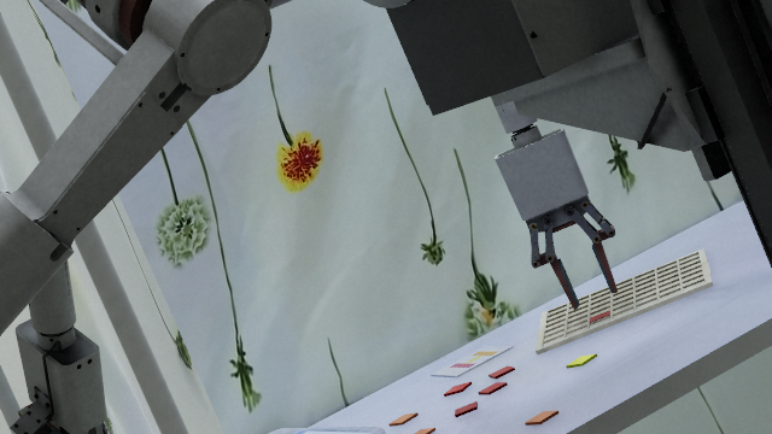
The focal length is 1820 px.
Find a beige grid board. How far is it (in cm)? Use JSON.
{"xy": [568, 329], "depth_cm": 216.2}
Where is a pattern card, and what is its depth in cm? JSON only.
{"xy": [489, 352], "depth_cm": 223.0}
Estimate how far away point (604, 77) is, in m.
1.466
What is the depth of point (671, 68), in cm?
138.2
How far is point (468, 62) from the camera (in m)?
1.483
